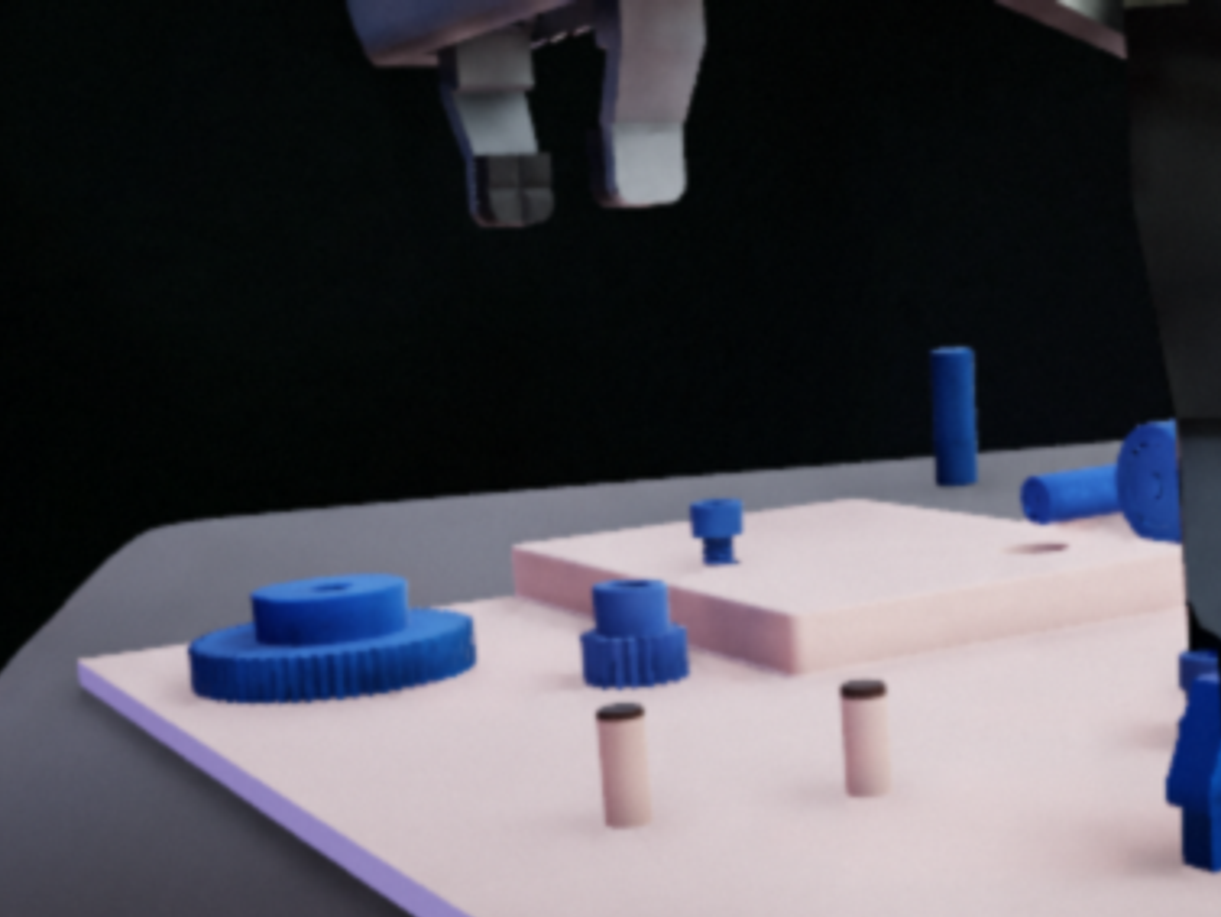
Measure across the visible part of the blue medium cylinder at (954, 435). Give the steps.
Real size ≈ 4.9 cm
Endpoints: (951, 349), (956, 485)
Size in the image = √((956 - 951)² + (485 - 349)²) = 136 px
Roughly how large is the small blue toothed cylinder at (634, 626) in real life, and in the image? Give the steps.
Real size ≈ 2.2 cm
Endpoints: (634, 580), (634, 690)
Size in the image = 690 - 580 = 110 px
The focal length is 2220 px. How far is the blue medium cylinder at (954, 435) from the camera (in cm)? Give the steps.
Depth = focal length · real size / size in the image = 2220 · 4.9 / 136 = 80.0 cm
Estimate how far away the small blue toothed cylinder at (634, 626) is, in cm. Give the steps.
Depth = focal length · real size / size in the image = 2220 · 2.2 / 110 = 44.4 cm
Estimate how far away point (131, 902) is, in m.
0.35
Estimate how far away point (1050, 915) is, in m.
0.29
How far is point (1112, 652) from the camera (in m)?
0.46
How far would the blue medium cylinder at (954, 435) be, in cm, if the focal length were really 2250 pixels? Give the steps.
Depth = focal length · real size / size in the image = 2250 · 4.9 / 136 = 81.1 cm
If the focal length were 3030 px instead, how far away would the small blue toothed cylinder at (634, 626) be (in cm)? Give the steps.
Depth = focal length · real size / size in the image = 3030 · 2.2 / 110 = 60.6 cm
